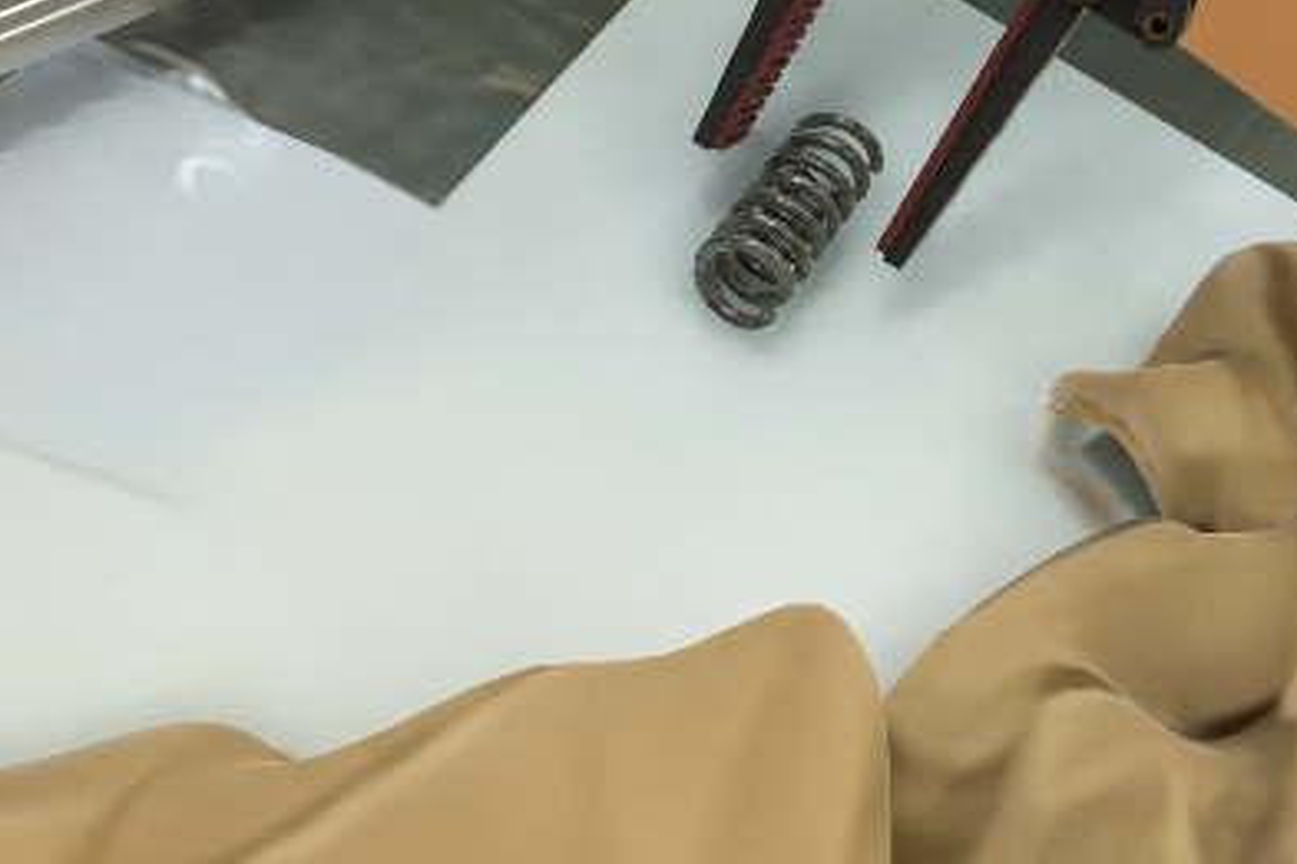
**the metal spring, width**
0.025 meters

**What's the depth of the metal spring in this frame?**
0.570 meters

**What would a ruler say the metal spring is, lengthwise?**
0.060 meters

